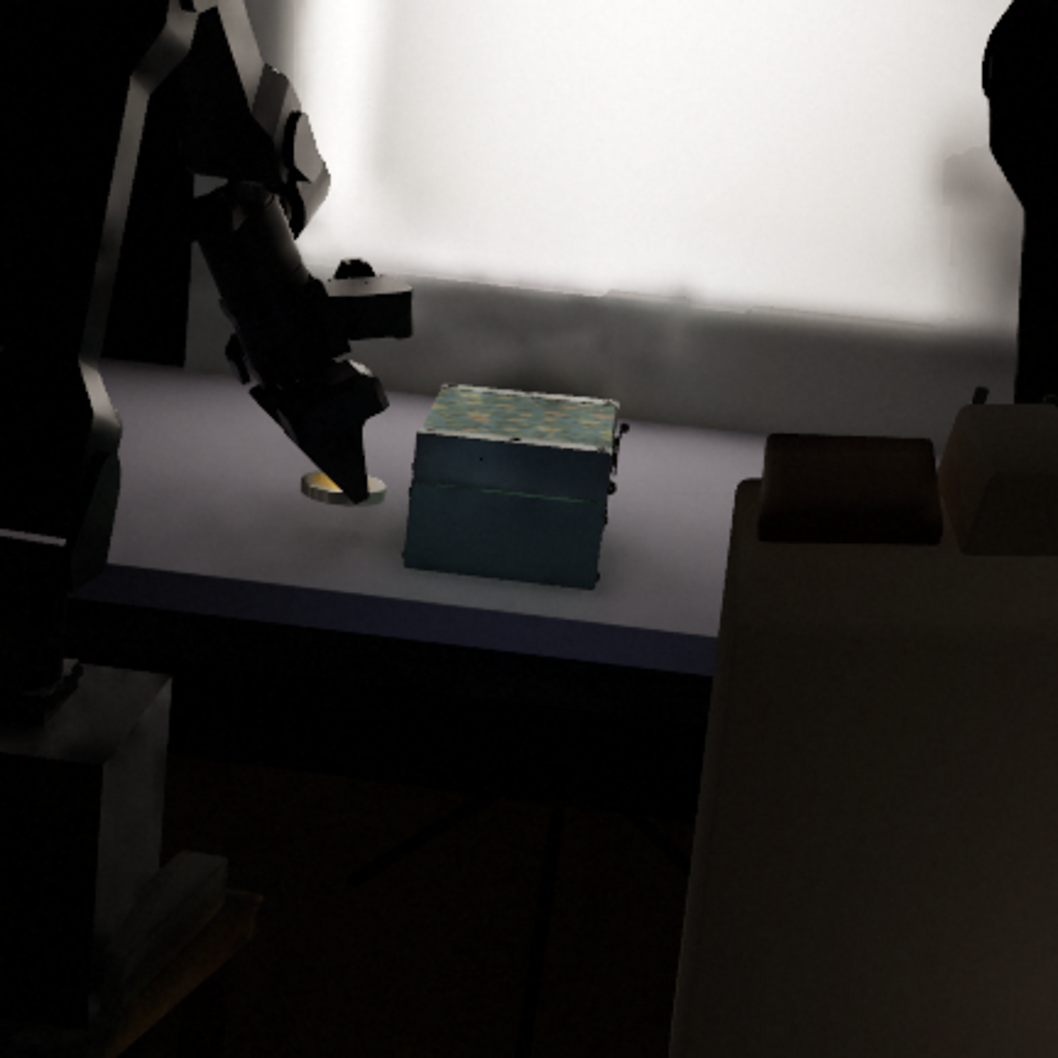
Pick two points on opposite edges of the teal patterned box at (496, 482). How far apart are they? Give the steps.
True size ≈ 12.2 cm
Edge pixels: (411, 472), (606, 495)
Apparent size = sqrt((606 - 411)^2 + (495 - 472)^2) = 196 px
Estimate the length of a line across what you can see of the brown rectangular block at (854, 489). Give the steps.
True size ≈ 6.2 cm
Edge pixels: (761, 487), (940, 491)
Apparent size = sqrt((940 - 761)^2 + (491 - 487)^2) = 179 px
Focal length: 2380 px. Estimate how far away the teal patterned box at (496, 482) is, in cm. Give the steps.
Distance = focal length * true size / apparent size = 2380 * 12.2 / 196 = 148.1 cm
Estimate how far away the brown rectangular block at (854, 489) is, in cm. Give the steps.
Distance = focal length * true size / apparent size = 2380 * 6.2 / 179 = 82.4 cm
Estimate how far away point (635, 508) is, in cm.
170.5
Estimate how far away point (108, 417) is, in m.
1.191
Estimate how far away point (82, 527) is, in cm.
115.0
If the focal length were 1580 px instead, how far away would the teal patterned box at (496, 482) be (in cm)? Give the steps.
Distance = focal length * true size / apparent size = 1580 * 12.2 / 196 = 98.3 cm
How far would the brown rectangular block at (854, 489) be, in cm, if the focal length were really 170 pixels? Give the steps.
Distance = focal length * true size / apparent size = 170 * 6.2 / 179 = 5.9 cm
